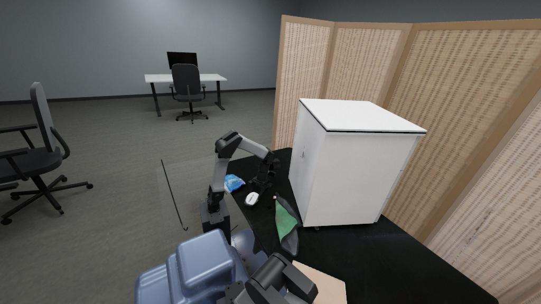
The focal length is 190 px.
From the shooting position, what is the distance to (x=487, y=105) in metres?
0.957

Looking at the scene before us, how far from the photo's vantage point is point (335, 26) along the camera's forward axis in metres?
1.427

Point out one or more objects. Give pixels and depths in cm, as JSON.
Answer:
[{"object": "white cabinet", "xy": [362, 145], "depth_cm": 72.8}, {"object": "blue tissue pack", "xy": [234, 183], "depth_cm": 117.0}]

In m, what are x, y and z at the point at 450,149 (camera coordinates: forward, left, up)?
(1.120, -1.055, 0.014)

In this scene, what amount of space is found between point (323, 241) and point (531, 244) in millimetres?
940

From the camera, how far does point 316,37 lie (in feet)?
4.678

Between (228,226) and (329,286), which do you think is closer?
(329,286)

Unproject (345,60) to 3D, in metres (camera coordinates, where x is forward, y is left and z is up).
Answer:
(1.476, -0.578, 0.709)

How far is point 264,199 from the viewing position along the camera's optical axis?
1128 millimetres

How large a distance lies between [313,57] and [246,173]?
40.72 inches

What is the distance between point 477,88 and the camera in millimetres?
981

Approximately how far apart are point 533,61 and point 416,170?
0.718 metres

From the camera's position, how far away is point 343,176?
2.616 ft

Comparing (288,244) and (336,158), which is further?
(288,244)

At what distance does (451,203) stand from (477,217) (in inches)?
4.80

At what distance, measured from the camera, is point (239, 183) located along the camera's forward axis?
3.896 feet

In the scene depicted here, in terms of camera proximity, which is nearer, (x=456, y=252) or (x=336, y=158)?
(x=336, y=158)

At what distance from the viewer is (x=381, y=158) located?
770 mm
